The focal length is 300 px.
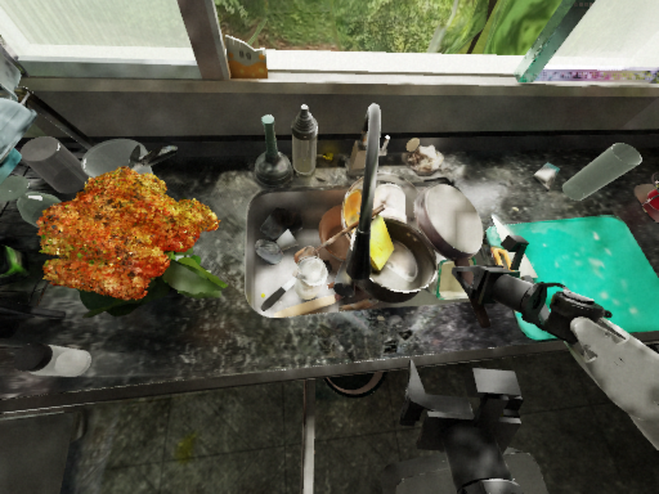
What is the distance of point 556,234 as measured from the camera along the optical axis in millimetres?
734

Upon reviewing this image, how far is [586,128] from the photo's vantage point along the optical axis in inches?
33.00

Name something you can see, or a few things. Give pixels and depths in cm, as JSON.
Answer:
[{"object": "dark rounded container", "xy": [267, 174], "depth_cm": 70.7}, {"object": "orange flowers", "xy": [137, 272], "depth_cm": 37.9}, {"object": "white rounded cylinder", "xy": [74, 363], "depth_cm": 49.5}, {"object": "glass", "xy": [630, 157], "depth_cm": 69.7}]

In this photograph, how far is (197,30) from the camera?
20.61 inches

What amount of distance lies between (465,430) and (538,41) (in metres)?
0.760

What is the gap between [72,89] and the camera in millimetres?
591

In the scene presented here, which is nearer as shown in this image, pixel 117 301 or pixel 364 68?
pixel 117 301

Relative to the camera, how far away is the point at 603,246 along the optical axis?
0.731 m

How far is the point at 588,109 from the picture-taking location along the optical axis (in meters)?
0.778

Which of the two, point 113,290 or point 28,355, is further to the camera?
point 28,355

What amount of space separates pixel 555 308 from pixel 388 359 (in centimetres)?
28.9

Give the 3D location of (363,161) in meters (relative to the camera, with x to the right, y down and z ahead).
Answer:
(0.085, -0.214, 0.743)

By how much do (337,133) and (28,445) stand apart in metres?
1.330

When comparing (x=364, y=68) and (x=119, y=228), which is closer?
(x=119, y=228)

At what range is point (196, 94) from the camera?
2.060 feet

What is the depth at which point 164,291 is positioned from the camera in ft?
1.704

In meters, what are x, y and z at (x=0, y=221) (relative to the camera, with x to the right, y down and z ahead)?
(-0.691, -0.053, 0.623)

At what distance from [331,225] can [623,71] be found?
0.775 m
